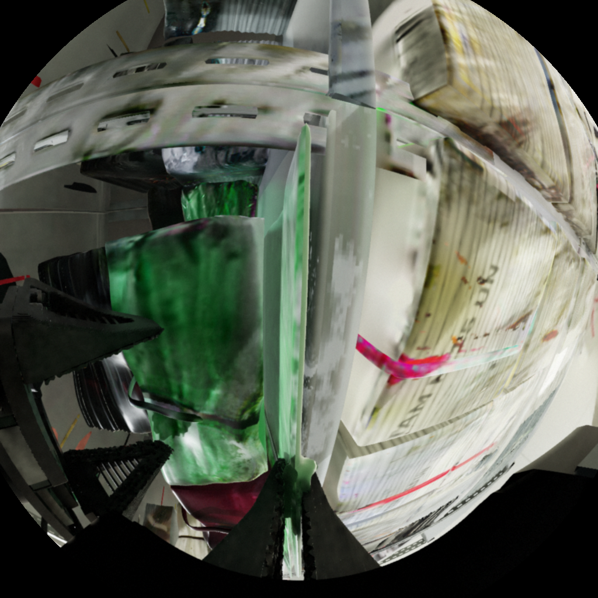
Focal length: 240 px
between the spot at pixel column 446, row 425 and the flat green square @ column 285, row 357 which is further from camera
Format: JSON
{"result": "spot at pixel column 446, row 425"}
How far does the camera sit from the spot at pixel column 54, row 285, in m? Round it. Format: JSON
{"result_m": 0.12}
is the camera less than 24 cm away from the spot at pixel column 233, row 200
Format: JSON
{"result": false}
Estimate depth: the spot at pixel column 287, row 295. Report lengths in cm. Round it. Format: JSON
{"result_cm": 7}
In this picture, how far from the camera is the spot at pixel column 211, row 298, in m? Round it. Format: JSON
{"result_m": 0.12}
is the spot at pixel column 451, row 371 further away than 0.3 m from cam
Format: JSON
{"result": false}
